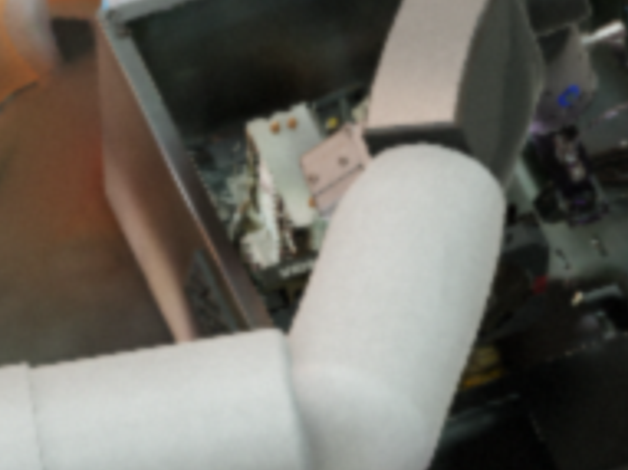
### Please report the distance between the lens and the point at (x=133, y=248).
~2.98 m.

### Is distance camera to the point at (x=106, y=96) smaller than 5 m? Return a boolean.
True

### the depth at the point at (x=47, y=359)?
~2.94 m.

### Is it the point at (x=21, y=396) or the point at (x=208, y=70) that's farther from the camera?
The point at (x=208, y=70).

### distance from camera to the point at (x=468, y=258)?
~2.37 m.

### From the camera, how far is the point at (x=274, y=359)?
~2.30 m.

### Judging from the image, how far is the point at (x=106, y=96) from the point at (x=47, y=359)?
~0.17 m.

